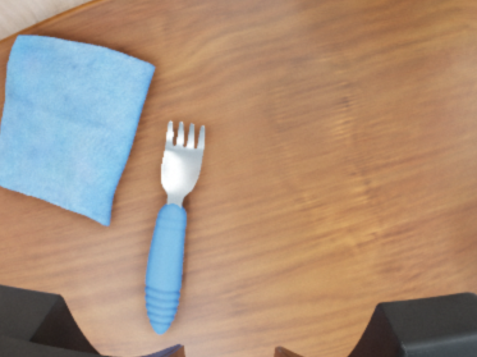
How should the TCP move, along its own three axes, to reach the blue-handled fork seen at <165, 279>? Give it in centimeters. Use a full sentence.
Using the gripper's own axes, the move from the fingertips to the blue-handled fork seen at <165, 279> is 4.2 cm left, 1.6 cm down and 7.1 cm forward.

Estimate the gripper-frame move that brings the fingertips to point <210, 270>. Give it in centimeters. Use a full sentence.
Measured from the fingertips in the gripper frame, point <210, 270> lies 1.5 cm left, 1.9 cm down and 8.6 cm forward.

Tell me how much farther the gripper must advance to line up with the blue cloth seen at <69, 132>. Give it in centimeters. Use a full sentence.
The approach depth from the fingertips to the blue cloth seen at <69, 132> is about 11.3 cm.

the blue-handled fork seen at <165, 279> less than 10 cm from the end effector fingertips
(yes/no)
Yes

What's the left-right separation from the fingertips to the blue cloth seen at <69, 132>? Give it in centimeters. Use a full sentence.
Measured left/right from the fingertips, the blue cloth seen at <69, 132> sits 11.0 cm left.

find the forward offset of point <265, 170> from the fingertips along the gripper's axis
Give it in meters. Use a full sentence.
Along where the gripper points, the separation between its tips and point <265, 170> is 0.109 m.

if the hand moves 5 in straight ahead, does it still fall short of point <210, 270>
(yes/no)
No

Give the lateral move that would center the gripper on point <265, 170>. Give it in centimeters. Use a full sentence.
Lining my fingers up with point <265, 170> takes a sideways move of 2.0 cm right.

